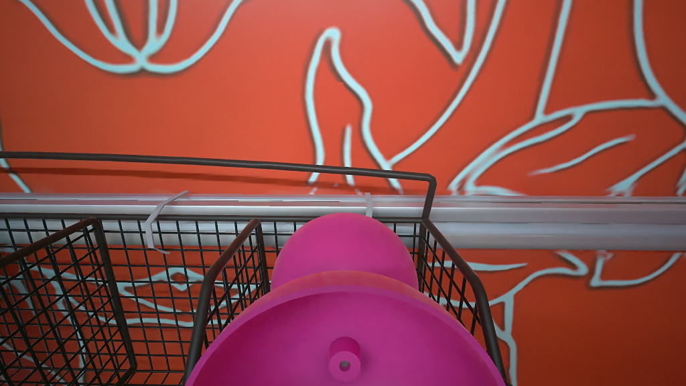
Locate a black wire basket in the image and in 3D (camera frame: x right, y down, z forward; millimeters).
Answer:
[210,277], at (-55, 35, 125)

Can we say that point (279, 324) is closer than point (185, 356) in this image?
Yes

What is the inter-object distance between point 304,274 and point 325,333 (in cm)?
3.3

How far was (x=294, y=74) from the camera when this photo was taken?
0.21m

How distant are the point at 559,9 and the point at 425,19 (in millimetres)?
85

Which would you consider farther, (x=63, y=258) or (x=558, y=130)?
(x=63, y=258)

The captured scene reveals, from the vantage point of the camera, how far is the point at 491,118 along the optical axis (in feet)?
0.70

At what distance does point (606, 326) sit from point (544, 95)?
0.21 metres

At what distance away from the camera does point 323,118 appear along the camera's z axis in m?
0.21

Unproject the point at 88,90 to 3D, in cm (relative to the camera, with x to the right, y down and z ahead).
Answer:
(-18.0, -7.2, 21.3)

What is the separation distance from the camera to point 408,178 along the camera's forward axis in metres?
0.17

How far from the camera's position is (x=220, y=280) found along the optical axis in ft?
0.84

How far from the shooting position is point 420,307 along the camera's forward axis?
7.0 cm

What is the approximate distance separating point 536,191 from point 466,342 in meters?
0.19

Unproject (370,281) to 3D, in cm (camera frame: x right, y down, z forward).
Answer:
(0.7, 2.1, 7.3)

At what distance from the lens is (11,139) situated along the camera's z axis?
0.23 m

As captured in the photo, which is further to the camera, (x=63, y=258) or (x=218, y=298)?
(x=63, y=258)

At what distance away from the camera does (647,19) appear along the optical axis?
0.19m
